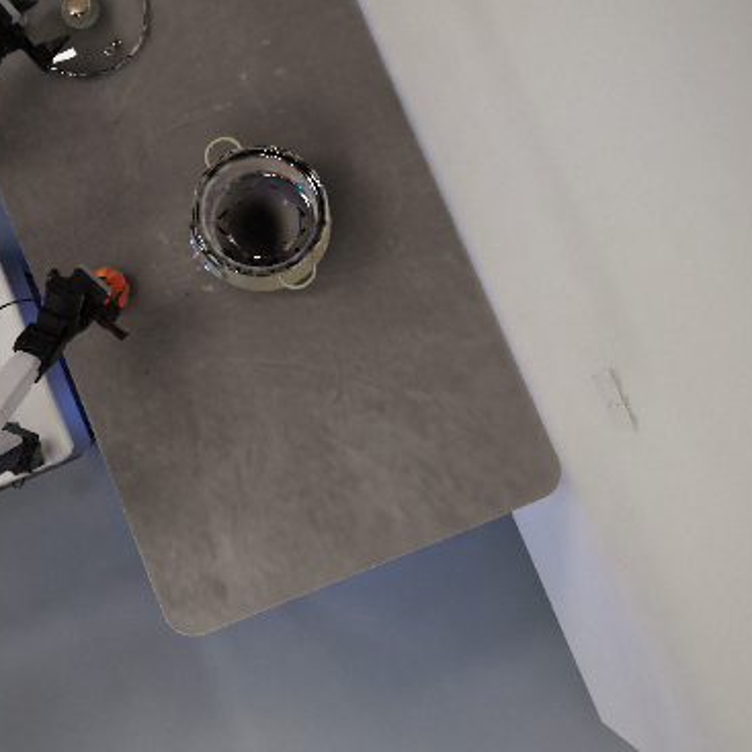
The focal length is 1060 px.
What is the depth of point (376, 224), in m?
2.01
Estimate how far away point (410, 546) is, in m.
1.94
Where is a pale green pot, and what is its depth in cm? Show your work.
Location: (244, 191)
Opposite edges: (247, 288), (275, 148)
Apparent size = √((275 - 247)² + (288 - 148)²) = 143 px
Actual size ≈ 25.5 cm
Depth = focal length × actual size / apparent size = 1060 × 25.5 / 143 = 189.0 cm
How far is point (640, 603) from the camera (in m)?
1.82
